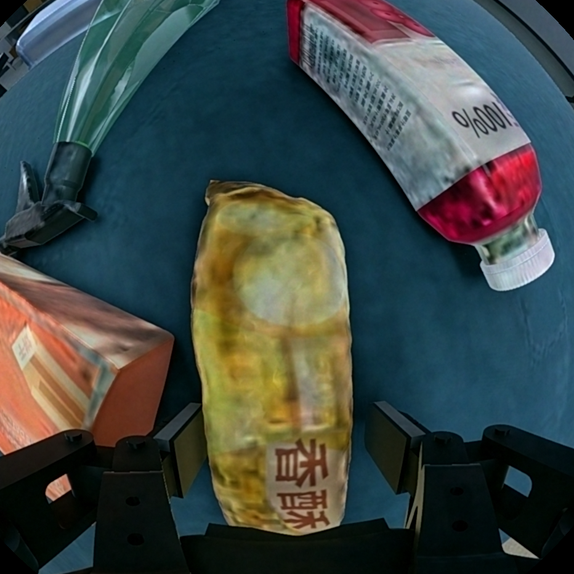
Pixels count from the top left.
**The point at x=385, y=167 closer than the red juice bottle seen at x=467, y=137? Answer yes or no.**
no

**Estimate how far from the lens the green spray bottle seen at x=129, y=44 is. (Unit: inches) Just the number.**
3.3

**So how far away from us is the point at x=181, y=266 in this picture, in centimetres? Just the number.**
11.5

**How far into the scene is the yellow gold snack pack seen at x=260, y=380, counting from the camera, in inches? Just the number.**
3.0

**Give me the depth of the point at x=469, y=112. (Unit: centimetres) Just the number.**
6.5

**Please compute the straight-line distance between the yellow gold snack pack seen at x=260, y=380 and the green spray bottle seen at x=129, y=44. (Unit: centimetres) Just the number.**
18.8

